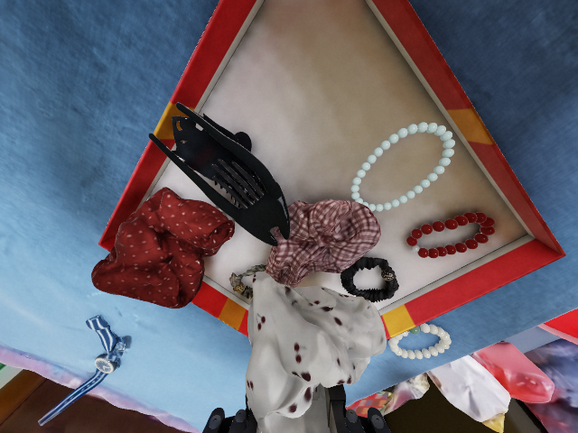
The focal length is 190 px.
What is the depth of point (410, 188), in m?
0.151
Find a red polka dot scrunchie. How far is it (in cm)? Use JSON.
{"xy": [141, 258], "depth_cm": 13.9}
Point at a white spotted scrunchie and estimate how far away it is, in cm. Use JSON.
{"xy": [323, 351], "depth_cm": 7.5}
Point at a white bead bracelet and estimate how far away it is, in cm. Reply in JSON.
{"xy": [424, 352], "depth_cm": 23.9}
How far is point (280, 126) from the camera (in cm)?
13.8
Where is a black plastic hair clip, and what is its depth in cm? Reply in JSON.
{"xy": [210, 160], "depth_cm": 13.5}
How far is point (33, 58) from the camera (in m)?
0.138
